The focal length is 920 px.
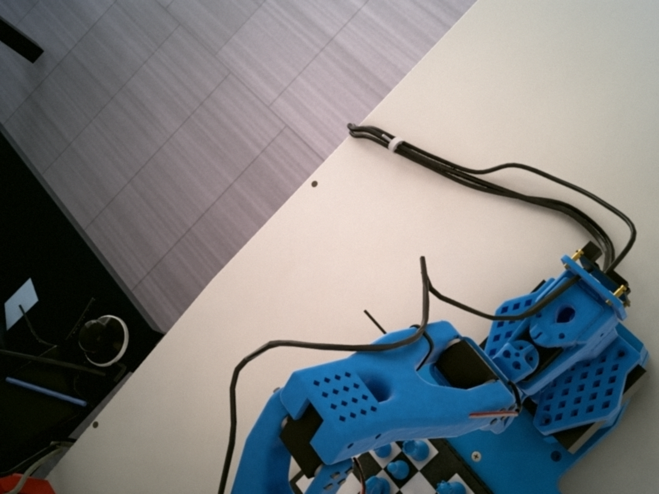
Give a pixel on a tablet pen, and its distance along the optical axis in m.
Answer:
(46, 391), 0.926 m

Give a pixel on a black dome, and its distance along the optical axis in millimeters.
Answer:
[103, 335], 899 millimeters

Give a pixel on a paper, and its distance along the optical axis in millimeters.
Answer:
(27, 300), 987 millimeters

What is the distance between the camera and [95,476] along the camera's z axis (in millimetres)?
873

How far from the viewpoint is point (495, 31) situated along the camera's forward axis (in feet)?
2.775

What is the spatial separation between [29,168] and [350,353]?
474mm

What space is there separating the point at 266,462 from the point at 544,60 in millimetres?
465

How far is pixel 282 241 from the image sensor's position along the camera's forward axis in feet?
2.850

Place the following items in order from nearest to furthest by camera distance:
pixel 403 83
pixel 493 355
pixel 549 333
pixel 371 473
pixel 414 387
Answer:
pixel 414 387, pixel 549 333, pixel 493 355, pixel 371 473, pixel 403 83

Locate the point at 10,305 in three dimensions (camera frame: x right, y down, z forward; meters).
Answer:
(-0.343, 0.063, 0.994)

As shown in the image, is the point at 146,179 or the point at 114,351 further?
the point at 146,179

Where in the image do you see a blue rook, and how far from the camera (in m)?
[421,451], 0.723 m

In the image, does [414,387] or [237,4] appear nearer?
[414,387]

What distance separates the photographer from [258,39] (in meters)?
1.913

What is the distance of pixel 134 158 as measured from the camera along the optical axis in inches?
76.77

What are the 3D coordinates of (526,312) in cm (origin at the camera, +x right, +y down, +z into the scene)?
(13.0, 4.3, 61.1)

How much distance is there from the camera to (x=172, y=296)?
180.2 centimetres

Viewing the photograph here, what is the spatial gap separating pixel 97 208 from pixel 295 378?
1540mm

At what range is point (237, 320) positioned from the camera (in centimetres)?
86.2

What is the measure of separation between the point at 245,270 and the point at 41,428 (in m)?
0.264

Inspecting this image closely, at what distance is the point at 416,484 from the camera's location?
0.728 meters
